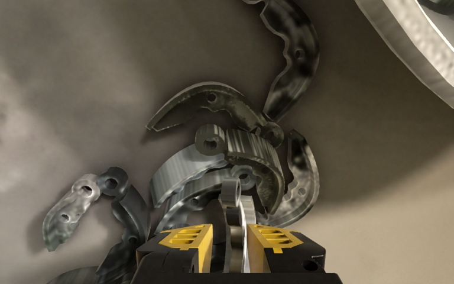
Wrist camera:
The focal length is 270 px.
Q: Is the gap between the fingertips and the dark curved metal casting seen at 122,262 smaller than 200 mm?
A. No
B. Yes
A: B
Q: Is the gap between the fingertips and pixel 139,237 smaller than 30 mm?
A. Yes
B. No
A: B
Q: Is the gap between the fingertips and pixel 205,200 smaller than 40 mm?
A. Yes
B. No
A: A
Q: Is the gap between the fingertips and pixel 170,171 smaller than 100 mm?
A. No
B. Yes
A: B
